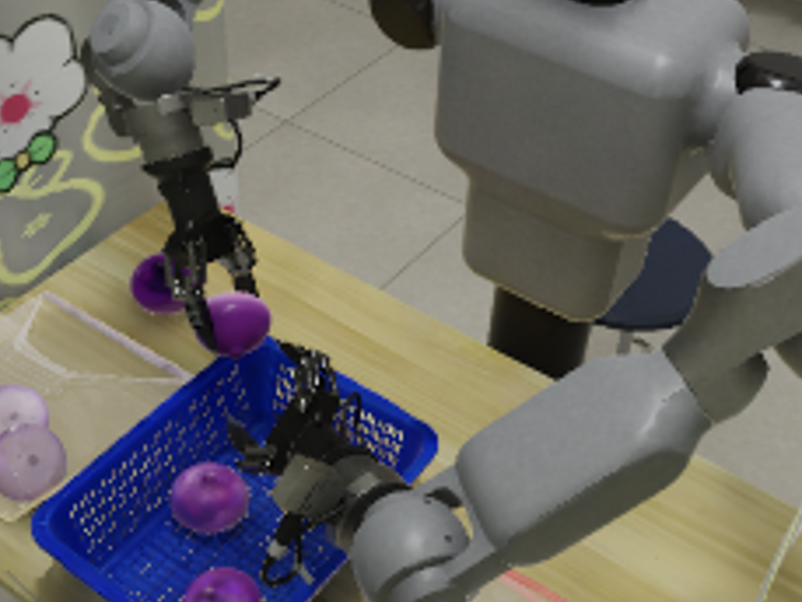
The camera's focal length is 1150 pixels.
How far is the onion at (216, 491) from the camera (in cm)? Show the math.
Physical size ≈ 7.5 cm
Opposite edges: (184, 524), (236, 472)
Size in the image = √((236 - 184)² + (524 - 472)²) = 74 px
Distance from the camera = focal length × physical size / size in the image = 1150 × 7.5 / 74 = 116.6 cm
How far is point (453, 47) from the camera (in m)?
1.19
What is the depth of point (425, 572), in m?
0.85
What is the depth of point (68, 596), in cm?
115.1
